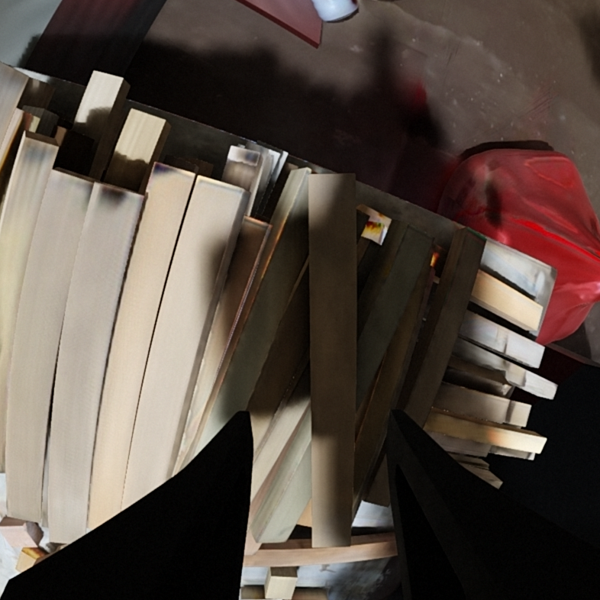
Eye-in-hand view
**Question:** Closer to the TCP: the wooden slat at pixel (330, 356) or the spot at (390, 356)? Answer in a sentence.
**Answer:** Closer one's the wooden slat at pixel (330, 356).

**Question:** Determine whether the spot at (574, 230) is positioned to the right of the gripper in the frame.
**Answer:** yes

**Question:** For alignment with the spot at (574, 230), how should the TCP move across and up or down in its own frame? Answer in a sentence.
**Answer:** The in-plane displacement from the gripper axis to the spot at (574, 230) amounts to 29.3 cm right and 4.4 cm down.

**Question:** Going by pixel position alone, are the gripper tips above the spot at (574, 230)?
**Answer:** No.

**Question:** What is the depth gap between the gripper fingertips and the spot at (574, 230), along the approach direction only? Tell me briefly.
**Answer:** Still 30.2 cm.

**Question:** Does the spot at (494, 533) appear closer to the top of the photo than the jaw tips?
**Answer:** No.

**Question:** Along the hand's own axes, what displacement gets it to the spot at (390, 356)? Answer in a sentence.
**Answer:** Go 3.5 cm right, 3.4 cm down and 7.9 cm forward.

